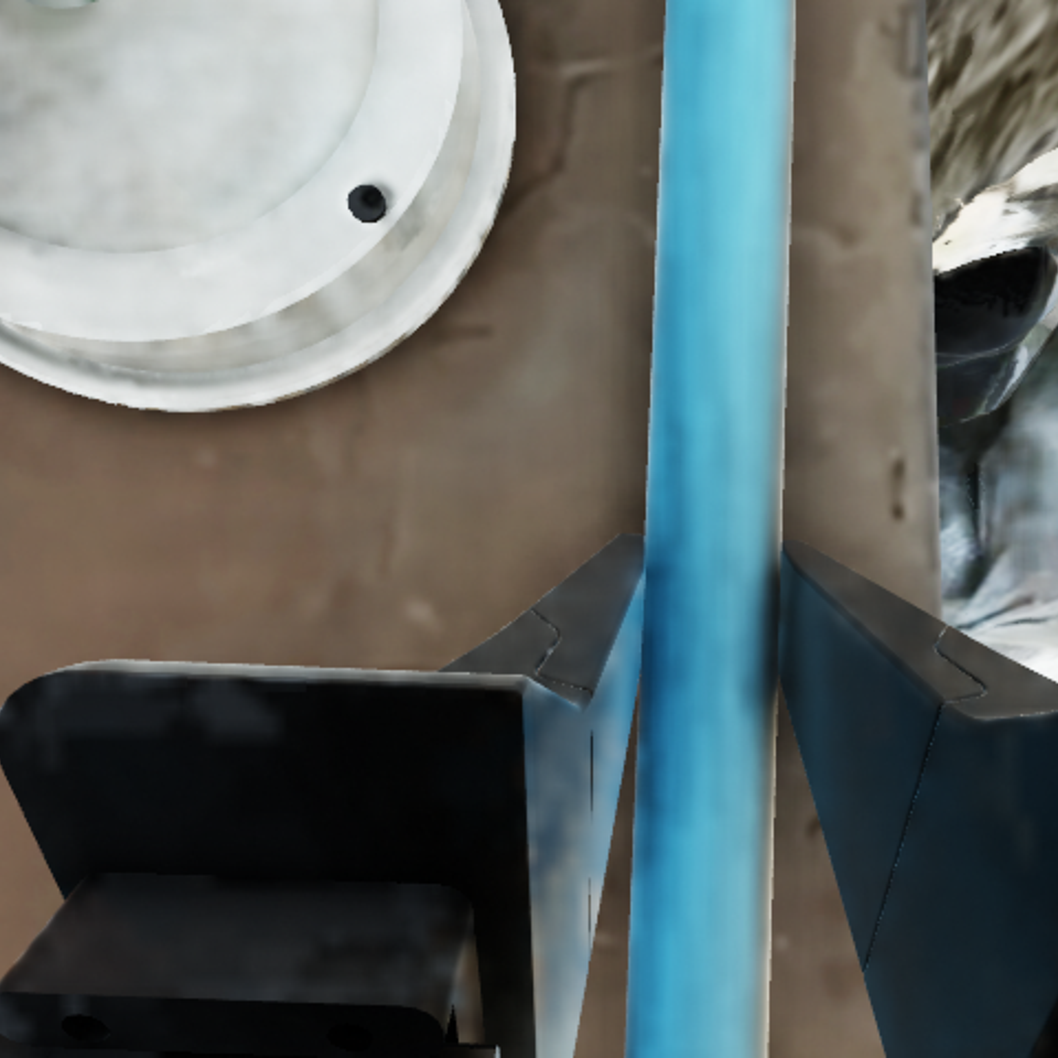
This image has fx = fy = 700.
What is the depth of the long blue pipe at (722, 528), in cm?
10.3
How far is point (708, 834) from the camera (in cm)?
9.3
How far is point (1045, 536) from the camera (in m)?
0.412
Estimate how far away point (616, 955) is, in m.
0.127
